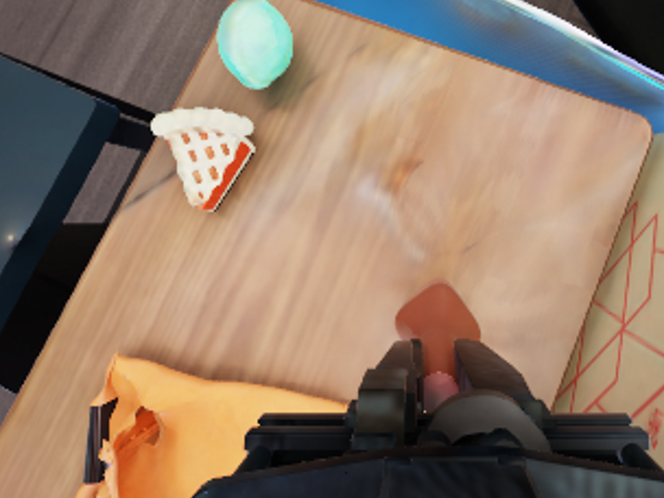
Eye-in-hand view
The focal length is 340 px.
please estimate depth for the turquoise toy lemon at <263, 53>
Report lengths in centimeters. Roughly is fine. 21 cm
What's the camera depth reading for the toy pie slice at <193, 140>? Report lengths in centimeters. Roughly is fine. 25 cm
Which one's further back, pixel <156, 64> or pixel <643, 208>? pixel <156, 64>
Is it pixel <350, 479> or pixel <169, 374> that's farther from the camera? pixel <169, 374>
Looking at this photo, what's the depth of pixel <267, 55>? Report lengths in centimeters. Roughly is fine. 21 cm
Can you estimate how far the toy pie slice at <193, 140> is from pixel <169, 374>? Report lengths in centimeters. Roughly is fine. 15 cm
